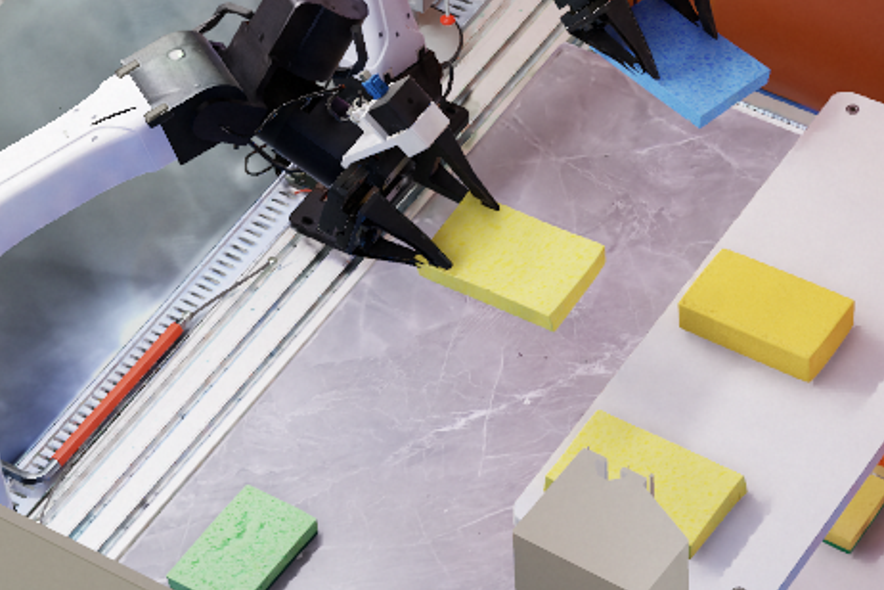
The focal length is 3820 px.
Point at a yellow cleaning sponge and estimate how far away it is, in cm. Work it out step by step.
Position in the image: (530, 290)
Opposite edges: (438, 230), (585, 291)
Apparent size = √((585 − 438)² + (291 − 230)²) = 159 px
Physical size ≈ 12.2 cm
Distance from the camera = focal length × physical size / apparent size = 3820 × 12.2 / 159 = 293.1 cm
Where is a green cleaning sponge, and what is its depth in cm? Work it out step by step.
Position in the image: (243, 573)
Opposite edges: (210, 524), (275, 581)
Apparent size = √((275 − 210)² + (581 − 524)²) = 86 px
Physical size ≈ 7.3 cm
Distance from the camera = focal length × physical size / apparent size = 3820 × 7.3 / 86 = 324.3 cm
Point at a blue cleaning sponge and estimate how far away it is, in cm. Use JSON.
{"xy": [680, 50], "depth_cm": 294.5}
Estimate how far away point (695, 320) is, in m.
2.783
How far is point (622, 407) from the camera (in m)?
2.752
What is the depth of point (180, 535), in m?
3.142
